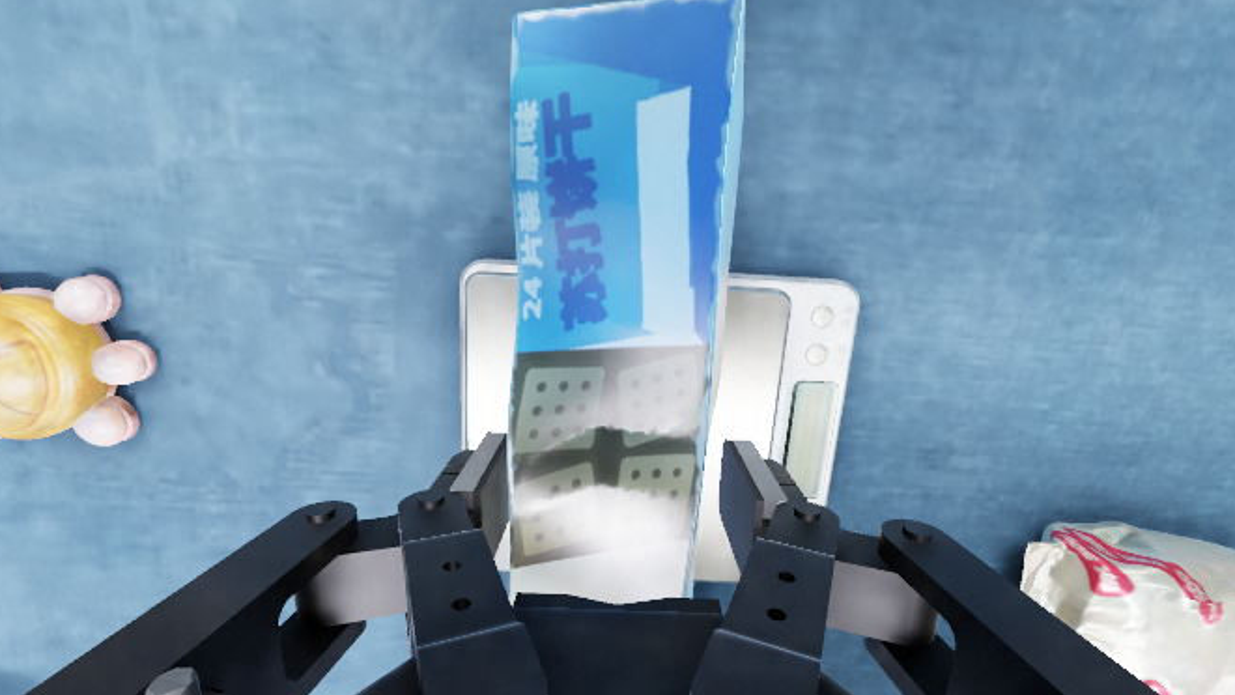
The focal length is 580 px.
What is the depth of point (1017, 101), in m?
0.173
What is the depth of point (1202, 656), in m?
0.177
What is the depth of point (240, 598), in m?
0.083
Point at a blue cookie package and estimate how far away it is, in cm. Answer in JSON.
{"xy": [654, 150], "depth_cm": 11.9}
